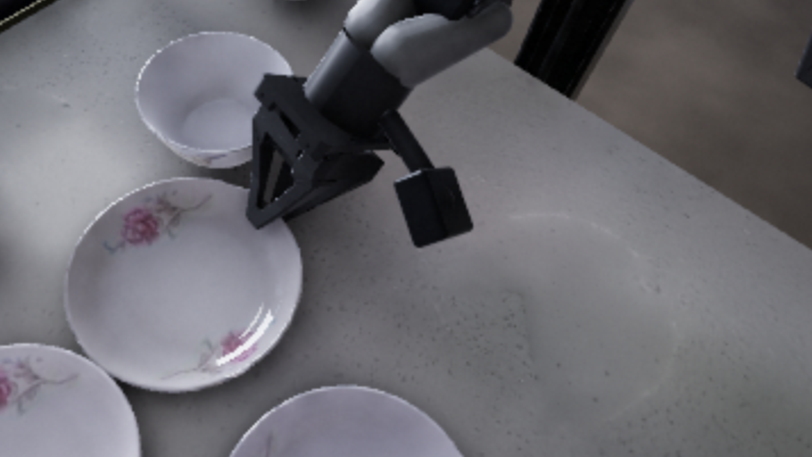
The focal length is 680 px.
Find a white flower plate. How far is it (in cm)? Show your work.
Location: (178, 323)
Opposite edges: (64, 284), (301, 284)
Span in pixels = 301 - 64 = 237 px
Actual span ≈ 15.2 cm
Depth = focal length · actual span / span in pixels = 680 · 15.2 / 237 = 43.6 cm
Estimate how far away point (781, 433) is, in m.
0.447
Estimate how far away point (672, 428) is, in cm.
44.3
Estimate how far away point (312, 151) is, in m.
0.384
